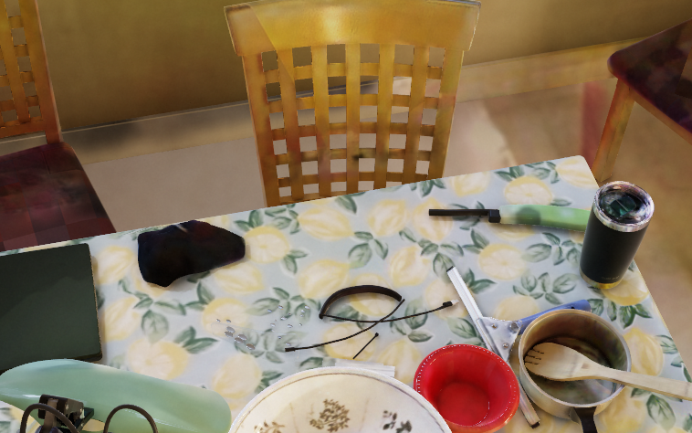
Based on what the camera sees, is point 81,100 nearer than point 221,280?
No

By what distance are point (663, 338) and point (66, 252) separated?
3.075 feet

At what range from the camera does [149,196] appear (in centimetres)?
282.8

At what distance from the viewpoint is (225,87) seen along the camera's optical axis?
2820 mm

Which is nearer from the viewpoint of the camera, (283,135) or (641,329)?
(641,329)

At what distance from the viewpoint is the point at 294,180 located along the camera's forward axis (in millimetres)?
2156

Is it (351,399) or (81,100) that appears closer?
(351,399)

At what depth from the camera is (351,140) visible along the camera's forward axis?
2.094m

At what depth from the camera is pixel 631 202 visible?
1.692 m

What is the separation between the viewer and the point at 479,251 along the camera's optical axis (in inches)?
71.81

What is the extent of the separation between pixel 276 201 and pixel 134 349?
22.79 inches

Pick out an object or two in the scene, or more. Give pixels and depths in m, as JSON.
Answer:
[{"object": "chair", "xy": [49, 192], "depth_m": 2.275}, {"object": "red bowl", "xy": [482, 384], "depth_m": 1.660}, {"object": "dark laptop", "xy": [59, 322], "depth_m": 1.690}]

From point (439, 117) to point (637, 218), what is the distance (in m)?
0.483

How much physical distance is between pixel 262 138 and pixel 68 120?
0.900m

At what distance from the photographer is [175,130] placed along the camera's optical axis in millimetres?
2872

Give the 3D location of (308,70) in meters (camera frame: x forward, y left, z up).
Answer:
(1.983, 0.067, 0.256)

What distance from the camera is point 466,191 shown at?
1.903 meters

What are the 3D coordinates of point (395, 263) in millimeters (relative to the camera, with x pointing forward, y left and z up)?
(1803, -80, -75)
